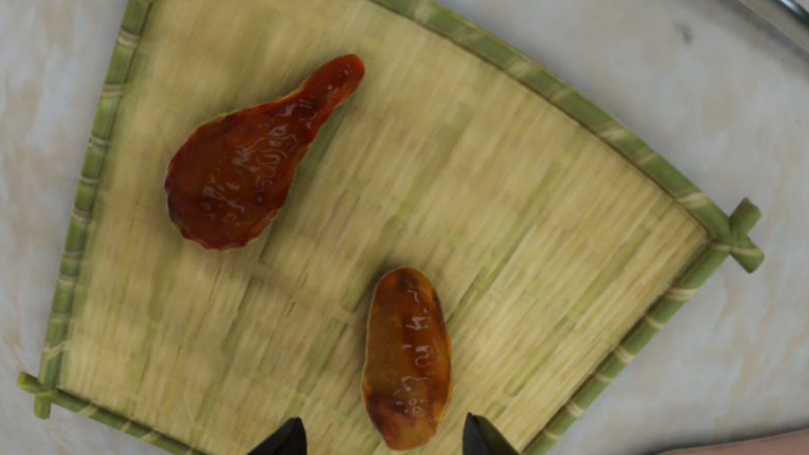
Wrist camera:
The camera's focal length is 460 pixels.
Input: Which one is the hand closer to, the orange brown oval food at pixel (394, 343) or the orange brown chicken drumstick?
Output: The orange brown oval food.
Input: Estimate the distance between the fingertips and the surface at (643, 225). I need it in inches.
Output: 3.9 in.
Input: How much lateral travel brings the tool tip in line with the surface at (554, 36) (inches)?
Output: Right: 2.1 in.
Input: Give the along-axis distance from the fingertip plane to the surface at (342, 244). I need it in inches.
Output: 2.2 in.
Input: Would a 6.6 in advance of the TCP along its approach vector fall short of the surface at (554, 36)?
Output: No.
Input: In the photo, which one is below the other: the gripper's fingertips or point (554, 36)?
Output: The gripper's fingertips.
